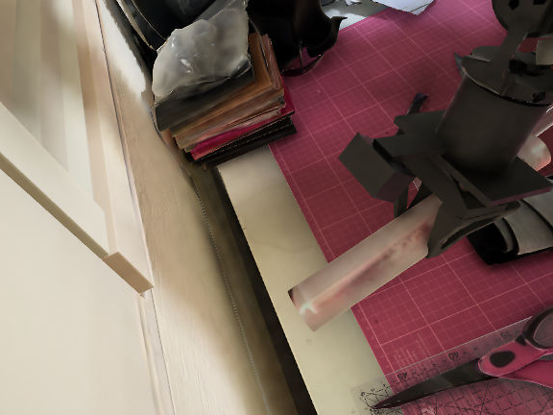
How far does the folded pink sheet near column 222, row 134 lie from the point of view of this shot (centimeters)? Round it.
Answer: 60 cm.
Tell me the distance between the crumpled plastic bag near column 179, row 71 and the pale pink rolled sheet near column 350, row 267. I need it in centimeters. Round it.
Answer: 32 cm.
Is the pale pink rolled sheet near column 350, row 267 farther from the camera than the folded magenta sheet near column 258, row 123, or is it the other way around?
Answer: The folded magenta sheet.
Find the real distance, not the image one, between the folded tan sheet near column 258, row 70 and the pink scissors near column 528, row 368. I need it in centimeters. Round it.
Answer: 42 cm.
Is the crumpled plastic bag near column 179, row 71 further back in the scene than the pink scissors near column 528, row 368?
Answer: Yes.
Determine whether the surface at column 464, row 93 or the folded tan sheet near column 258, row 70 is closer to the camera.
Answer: The surface at column 464, row 93.
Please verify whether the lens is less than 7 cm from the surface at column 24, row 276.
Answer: No.
